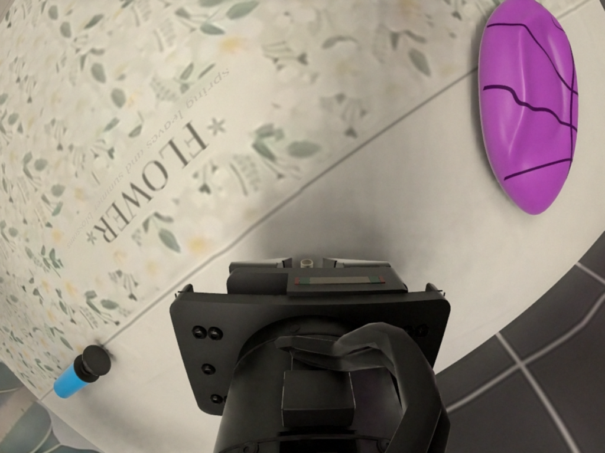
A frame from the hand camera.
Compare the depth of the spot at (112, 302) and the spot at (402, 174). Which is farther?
spot at (112, 302)
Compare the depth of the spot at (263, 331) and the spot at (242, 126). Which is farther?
spot at (242, 126)
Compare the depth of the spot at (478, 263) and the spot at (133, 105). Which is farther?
spot at (478, 263)
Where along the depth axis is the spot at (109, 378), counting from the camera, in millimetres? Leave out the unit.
254
